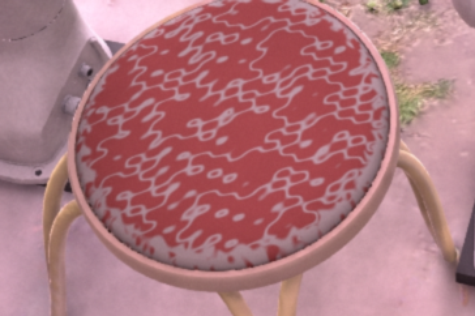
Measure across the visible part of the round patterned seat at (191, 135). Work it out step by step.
Real size ≈ 27.4 cm
Opposite edges: (77, 135), (387, 135)
Size in pixels = 387 − 77 = 310 px
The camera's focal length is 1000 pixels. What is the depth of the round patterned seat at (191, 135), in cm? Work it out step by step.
Distance from the camera = focal length × real size / size in pixels = 1000 × 27.4 / 310 = 88.4 cm
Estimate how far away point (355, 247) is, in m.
1.109
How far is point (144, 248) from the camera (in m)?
0.829
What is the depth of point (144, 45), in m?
0.928
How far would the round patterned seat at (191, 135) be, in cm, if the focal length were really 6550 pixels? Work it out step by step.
Distance from the camera = focal length × real size / size in pixels = 6550 × 27.4 / 310 = 578.9 cm
